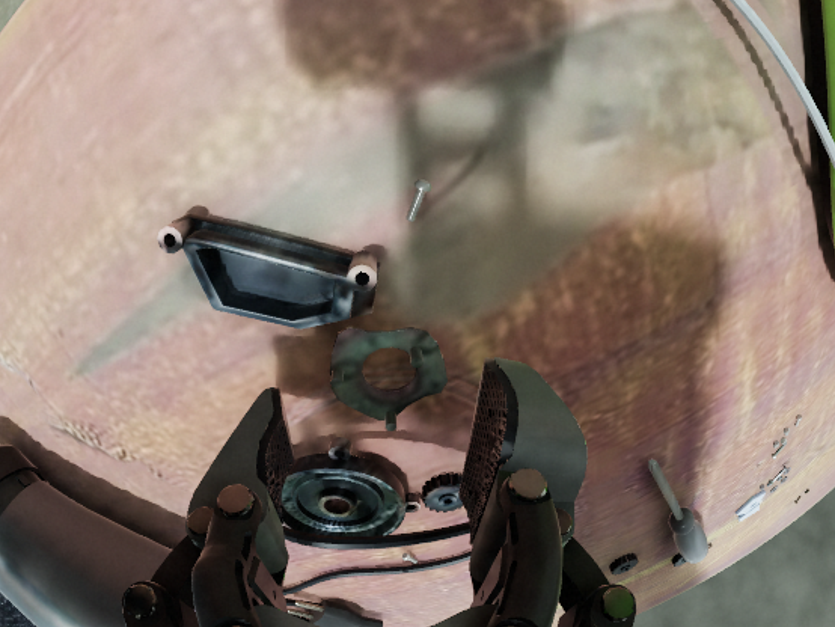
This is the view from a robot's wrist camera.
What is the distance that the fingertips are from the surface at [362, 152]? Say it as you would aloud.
Seven centimetres
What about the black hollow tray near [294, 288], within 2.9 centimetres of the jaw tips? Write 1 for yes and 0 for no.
0
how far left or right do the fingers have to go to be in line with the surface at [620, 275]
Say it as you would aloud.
Right: eight centimetres
